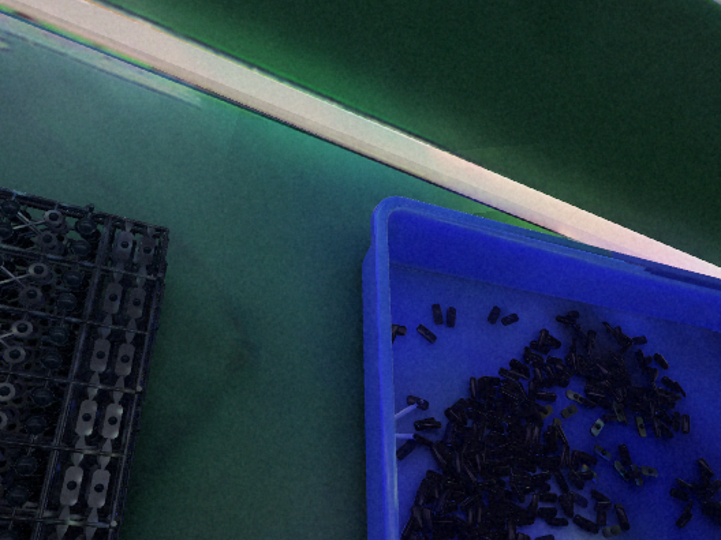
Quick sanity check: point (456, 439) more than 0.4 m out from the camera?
Yes
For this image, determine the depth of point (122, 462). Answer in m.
0.339
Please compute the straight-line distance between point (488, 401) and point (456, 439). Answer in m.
0.041
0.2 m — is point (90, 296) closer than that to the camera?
No
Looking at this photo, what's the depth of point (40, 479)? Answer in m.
0.362
